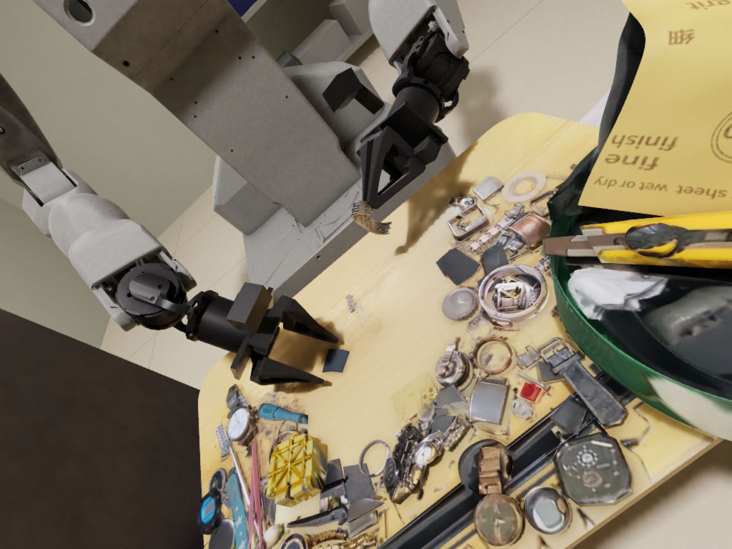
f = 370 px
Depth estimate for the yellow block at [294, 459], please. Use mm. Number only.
384
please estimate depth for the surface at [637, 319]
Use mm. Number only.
257
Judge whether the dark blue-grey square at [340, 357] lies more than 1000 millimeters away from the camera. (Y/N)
N.
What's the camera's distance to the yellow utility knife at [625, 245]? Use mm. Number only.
260
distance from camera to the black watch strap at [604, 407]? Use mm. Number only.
267
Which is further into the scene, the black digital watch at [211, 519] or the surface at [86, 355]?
surface at [86, 355]
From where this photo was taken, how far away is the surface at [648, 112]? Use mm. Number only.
272
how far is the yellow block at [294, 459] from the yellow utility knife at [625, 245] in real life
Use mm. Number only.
356
